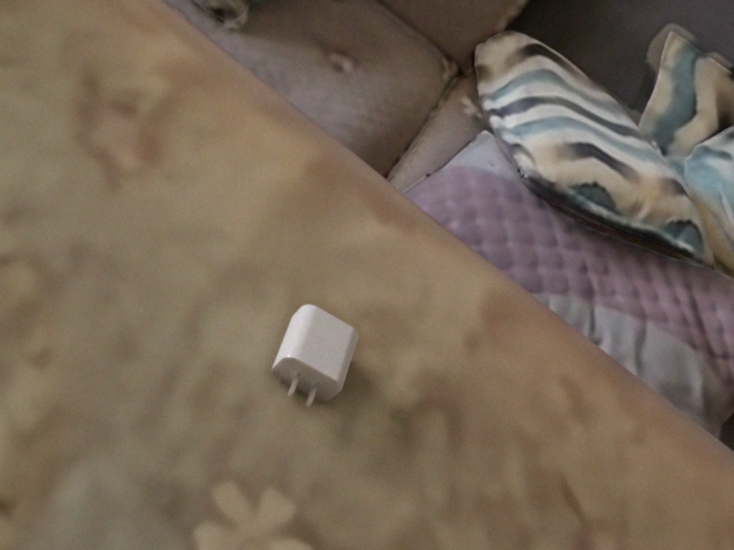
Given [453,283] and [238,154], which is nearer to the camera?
[238,154]

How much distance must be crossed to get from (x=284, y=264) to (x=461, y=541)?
212mm

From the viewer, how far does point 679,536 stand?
60.9 centimetres

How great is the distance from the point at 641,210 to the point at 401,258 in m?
0.62

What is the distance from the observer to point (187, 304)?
0.51 meters

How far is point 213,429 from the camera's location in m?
0.47

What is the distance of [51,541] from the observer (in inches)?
15.70

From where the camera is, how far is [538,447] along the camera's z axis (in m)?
0.59

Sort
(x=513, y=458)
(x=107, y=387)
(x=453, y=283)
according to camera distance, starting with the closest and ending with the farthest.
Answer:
(x=107, y=387) < (x=513, y=458) < (x=453, y=283)

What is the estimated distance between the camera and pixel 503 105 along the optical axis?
1290mm

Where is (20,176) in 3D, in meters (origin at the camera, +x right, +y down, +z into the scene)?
(-0.207, -0.059, 0.497)

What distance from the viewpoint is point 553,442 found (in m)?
0.60

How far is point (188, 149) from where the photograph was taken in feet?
1.88

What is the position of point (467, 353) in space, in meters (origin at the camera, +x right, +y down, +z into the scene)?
(0.073, 0.057, 0.601)

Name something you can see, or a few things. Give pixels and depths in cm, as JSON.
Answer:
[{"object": "white charger", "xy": [324, 341], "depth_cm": 50.7}, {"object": "striped cushion", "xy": [535, 127], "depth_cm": 118.6}]

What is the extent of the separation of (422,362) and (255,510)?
0.17m

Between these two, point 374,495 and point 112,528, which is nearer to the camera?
point 112,528

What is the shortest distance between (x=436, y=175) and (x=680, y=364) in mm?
421
